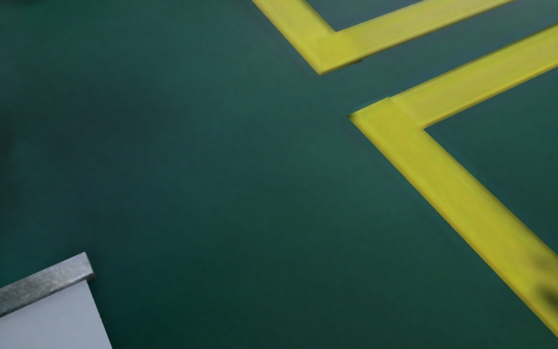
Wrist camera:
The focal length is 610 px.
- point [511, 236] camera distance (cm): 20.7
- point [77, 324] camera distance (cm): 18.9
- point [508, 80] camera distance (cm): 25.6
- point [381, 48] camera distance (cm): 27.2
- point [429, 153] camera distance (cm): 23.2
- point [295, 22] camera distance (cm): 28.7
